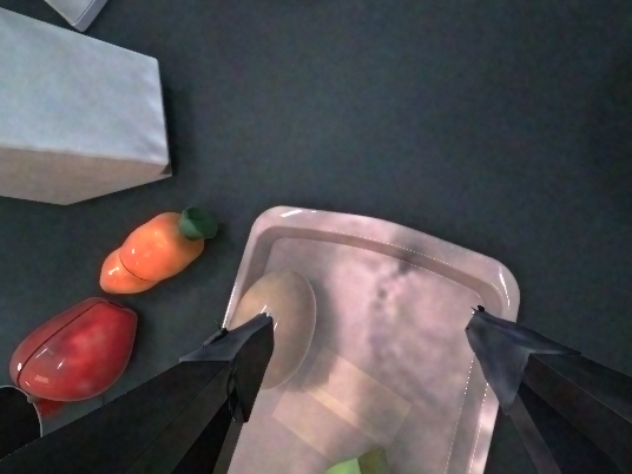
Prompt: Is pixel (x=124, y=177) more distant from the camera than 3 inches?
1. Yes
2. No
Response: 1

Prompt: Could you tell me how far apart pixel (x=579, y=101) and the red toy fruit at (x=81, y=359) really are?
1. 6.3 inches
2. 11.9 inches
Response: 2

Prompt: In terms of depth, which comes first from the camera: the red toy fruit at (x=81, y=359) or pixel (x=530, y=420)?
1. pixel (x=530, y=420)
2. the red toy fruit at (x=81, y=359)
Response: 1

Prompt: closest to cam between pixel (x=278, y=83) and pixel (x=579, y=101)?
1. pixel (x=278, y=83)
2. pixel (x=579, y=101)
Response: 2

